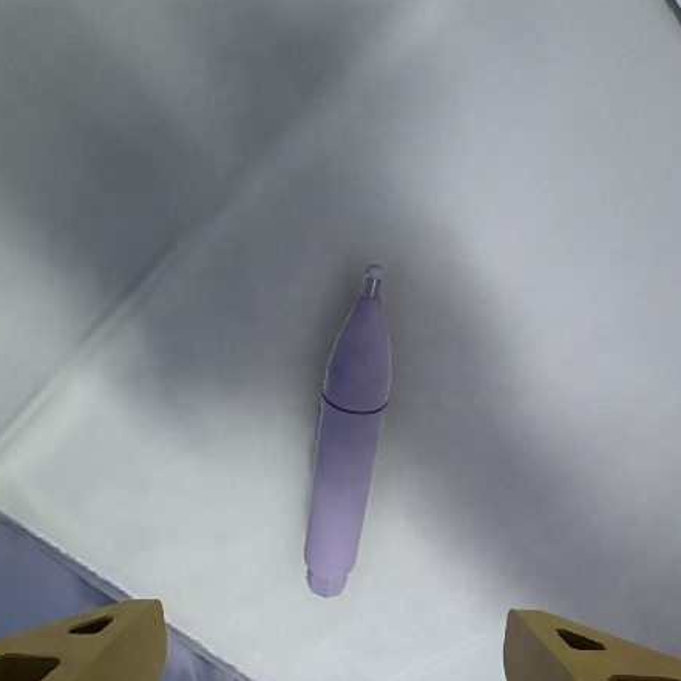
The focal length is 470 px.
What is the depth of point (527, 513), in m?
0.19
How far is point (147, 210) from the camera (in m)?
0.15
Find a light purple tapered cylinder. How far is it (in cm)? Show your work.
Position in the image: (325, 555)
Endpoints: (315, 424), (379, 436)
Size in pixels = √((379 - 315)² + (436 - 424)²) = 65 px
Real size ≈ 2.3 cm
Distance from the camera = focal length · real size / size in pixels = 470 · 2.3 / 65 = 16.6 cm
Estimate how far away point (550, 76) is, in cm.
12.6
